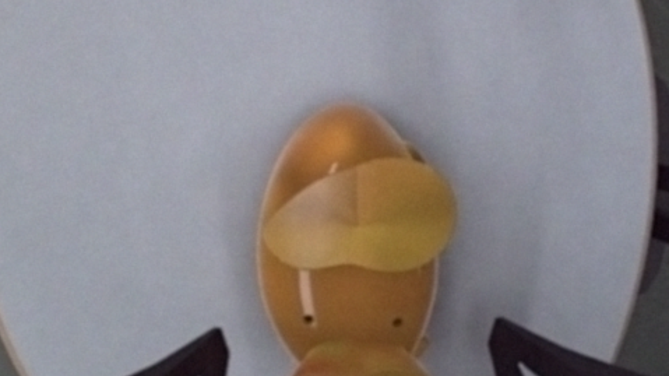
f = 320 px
Ignoring sideways offset, pixel (240, 102) is ahead of the fingertips along the tool axis by 5 centimeters.
Ignoring sideways offset, pixel (83, 175) is ahead of the fingertips along the tool axis by 4 centimeters.
Ignoring sideways offset, pixel (148, 304) is ahead of the fingertips along the tool axis by 3 centimeters.
From the wrist cam's viewpoint, getting the tool on pixel (240, 102) means going up.
The TCP must translate sideways to align with pixel (148, 304), by 11 centimeters left.
For the fingers to line up with pixel (83, 175), the hand should shift 14 centimeters left.
The side-to-side move that centers the gripper on pixel (240, 102) is 5 centimeters left.
In the end effector frame, the vertical misalignment between the approach axis and pixel (83, 175) is 6 centimeters up.
